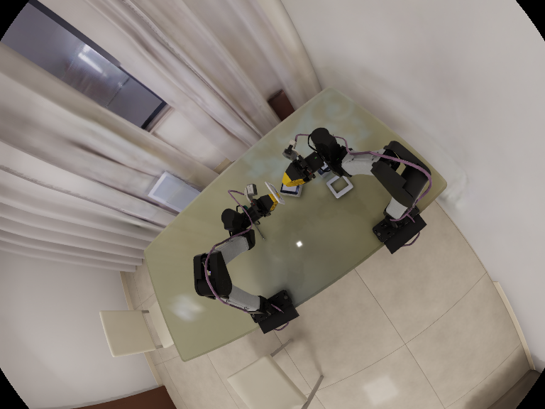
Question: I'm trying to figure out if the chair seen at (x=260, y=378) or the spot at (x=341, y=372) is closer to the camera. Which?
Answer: The chair seen at (x=260, y=378).

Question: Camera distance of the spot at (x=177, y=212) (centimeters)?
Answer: Roughly 219.3 centimetres.

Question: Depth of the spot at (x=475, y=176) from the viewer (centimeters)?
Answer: Roughly 74.5 centimetres.

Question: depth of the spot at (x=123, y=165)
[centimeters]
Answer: Roughly 148.2 centimetres.

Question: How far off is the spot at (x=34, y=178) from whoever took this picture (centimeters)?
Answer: Roughly 87.6 centimetres.

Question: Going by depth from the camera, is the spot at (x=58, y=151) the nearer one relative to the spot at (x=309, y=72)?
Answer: Yes.

